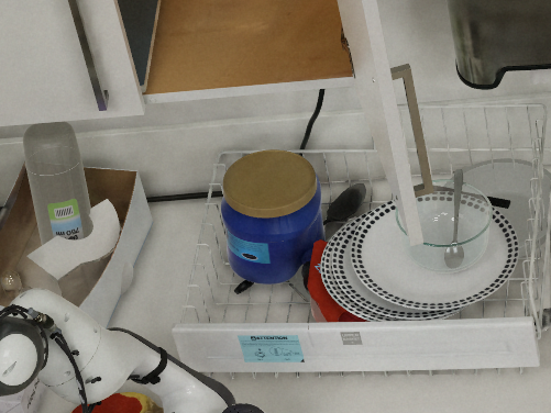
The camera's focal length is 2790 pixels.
Tell me how far into the scene the white dish rack at pixel x=453, y=350 sits, measured from the camera. Measure in meters. Tell me briefly.
Answer: Approximately 4.24 meters.
Guess how far the blue jar at pixel x=250, y=254 is from the lens. Measure in meters. Tell me briefly.
Answer: About 4.47 meters.
What is the distance between the camera and the surface at x=275, y=370? Measure in meters. Tell me briefly.
Answer: 4.33 meters from the camera.
Estimate the real-world distance between the white dish rack at pixel x=453, y=350 and the surface at x=1, y=333. Measure in meters. Tell me briefly.
Answer: ~0.89 meters
Checking: how far is the surface at x=526, y=152 from my camera right now? Measure in meters. Answer in a sentence.
Answer: Its depth is about 4.59 meters.
Depth estimate for the surface at x=1, y=333, please. Measure in meters. Tell me briefly.
Answer: Estimated at 3.61 meters.
Give the depth of the surface at x=431, y=380 relative to the camera. Measure in meters. Tell me briefly.
Answer: Roughly 4.31 meters from the viewpoint.
